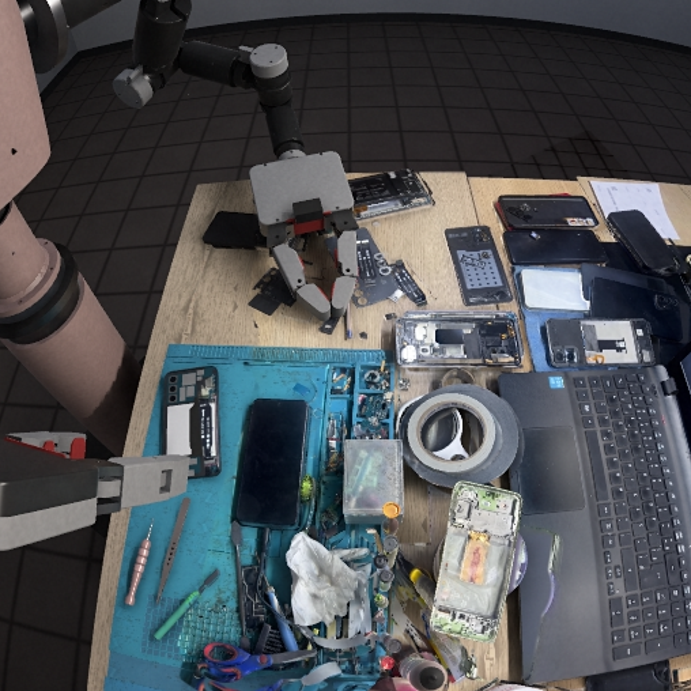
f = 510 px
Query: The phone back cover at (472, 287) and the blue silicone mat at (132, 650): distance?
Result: 66.7 centimeters
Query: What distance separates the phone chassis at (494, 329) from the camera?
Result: 67.7 centimeters
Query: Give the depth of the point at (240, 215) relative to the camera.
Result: 84.4 centimeters
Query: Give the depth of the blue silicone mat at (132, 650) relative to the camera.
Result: 47.7 centimeters
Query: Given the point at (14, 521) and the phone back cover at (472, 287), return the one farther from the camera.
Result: the phone back cover at (472, 287)
